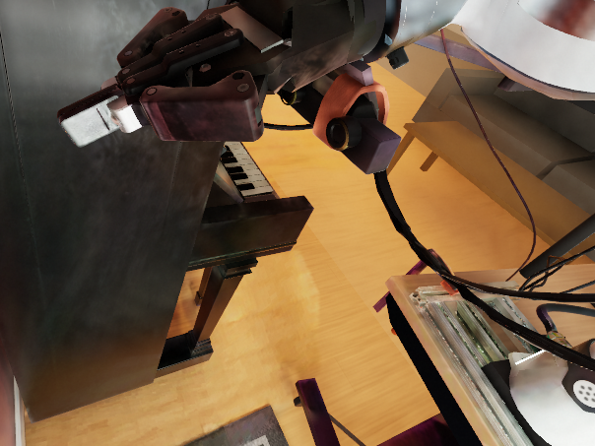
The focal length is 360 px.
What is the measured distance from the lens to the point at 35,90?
327 millimetres

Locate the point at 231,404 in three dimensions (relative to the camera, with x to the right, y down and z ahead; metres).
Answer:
(-0.256, 0.618, 1.302)

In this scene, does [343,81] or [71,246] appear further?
[71,246]

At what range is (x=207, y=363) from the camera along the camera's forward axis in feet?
4.438

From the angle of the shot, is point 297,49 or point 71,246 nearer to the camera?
point 297,49

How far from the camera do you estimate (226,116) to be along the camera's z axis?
0.524 feet

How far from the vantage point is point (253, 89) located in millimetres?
154

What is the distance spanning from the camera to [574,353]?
17.3cm

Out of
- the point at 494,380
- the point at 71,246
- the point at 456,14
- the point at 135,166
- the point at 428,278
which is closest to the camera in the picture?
the point at 456,14

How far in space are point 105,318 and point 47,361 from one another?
18.6cm

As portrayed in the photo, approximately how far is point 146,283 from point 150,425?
2.265 ft

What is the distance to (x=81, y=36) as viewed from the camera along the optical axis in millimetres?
316

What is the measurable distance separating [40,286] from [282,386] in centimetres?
105.5

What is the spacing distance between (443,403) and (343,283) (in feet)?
3.556

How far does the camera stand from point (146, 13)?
33.6cm

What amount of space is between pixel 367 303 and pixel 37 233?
1603 millimetres

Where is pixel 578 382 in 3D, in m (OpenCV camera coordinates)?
(0.389, 0.224, 0.663)

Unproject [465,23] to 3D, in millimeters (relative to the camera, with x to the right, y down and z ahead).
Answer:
(97, -125, 239)

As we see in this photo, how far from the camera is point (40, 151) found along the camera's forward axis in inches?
14.99

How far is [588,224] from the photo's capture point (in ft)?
3.268

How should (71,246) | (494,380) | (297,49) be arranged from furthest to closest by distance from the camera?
(494,380) → (71,246) → (297,49)

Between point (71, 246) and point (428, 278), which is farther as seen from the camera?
point (428, 278)

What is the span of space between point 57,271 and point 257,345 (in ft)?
3.415
